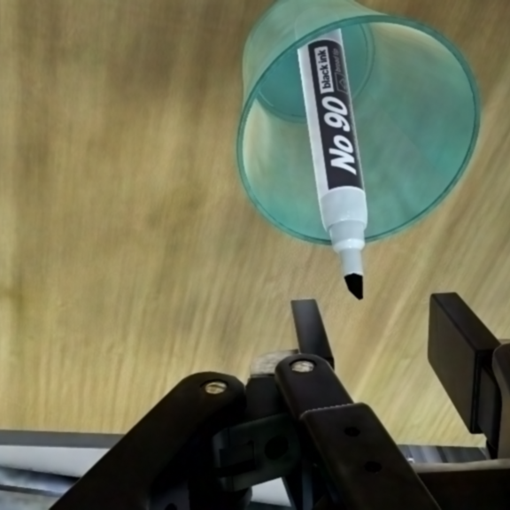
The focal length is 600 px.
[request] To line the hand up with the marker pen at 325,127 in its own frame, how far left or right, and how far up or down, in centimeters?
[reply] Go 0.8 centimeters to the left and 4.9 centimeters up.
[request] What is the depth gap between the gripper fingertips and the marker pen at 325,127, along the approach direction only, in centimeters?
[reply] 6.0 centimeters in the pointing direction.
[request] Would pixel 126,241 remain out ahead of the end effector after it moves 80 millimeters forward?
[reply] yep
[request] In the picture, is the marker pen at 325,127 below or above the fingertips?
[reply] The marker pen at 325,127 appears above the fingertips in the picture.
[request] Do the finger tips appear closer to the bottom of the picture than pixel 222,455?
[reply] Nope.
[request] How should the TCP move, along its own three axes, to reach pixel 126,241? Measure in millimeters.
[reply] The fingertips will meet pixel 126,241 after a gripper-frame move of 97 millimeters to the left, 14 millimeters down and 129 millimeters forward.
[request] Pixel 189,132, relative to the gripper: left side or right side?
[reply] Pixel 189,132? left.
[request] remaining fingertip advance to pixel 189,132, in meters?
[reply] 0.116 meters in the pointing direction.
